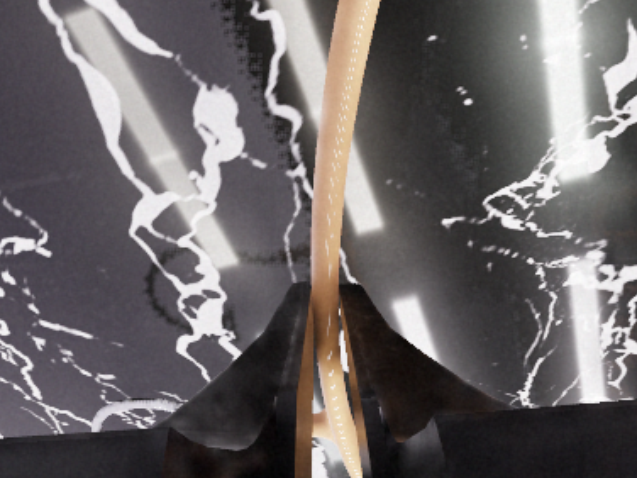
- Given the orange hanger at pixel (x=348, y=80) and the surface at (x=559, y=248), return the one closer to the camera.
- the orange hanger at pixel (x=348, y=80)
- From the camera, how far is the surface at (x=632, y=104)?
- 5.8 inches
- For the surface at (x=187, y=319) and the surface at (x=55, y=124), whose distance to the camera is larger?
- the surface at (x=187, y=319)
- Need depth of the surface at (x=446, y=114) from the camera.
- 5.9 inches
- How far does the surface at (x=48, y=366) lie from the point of view of this shot?
- 8.5 inches
